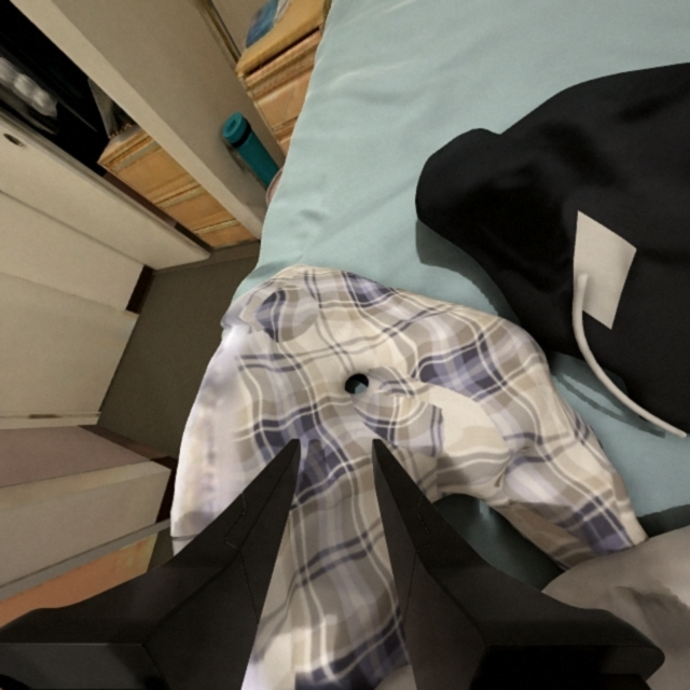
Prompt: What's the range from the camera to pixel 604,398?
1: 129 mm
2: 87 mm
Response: 1

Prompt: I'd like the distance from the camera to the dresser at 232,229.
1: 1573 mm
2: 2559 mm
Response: 1

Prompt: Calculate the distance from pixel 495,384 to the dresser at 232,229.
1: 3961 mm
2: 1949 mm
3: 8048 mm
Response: 2

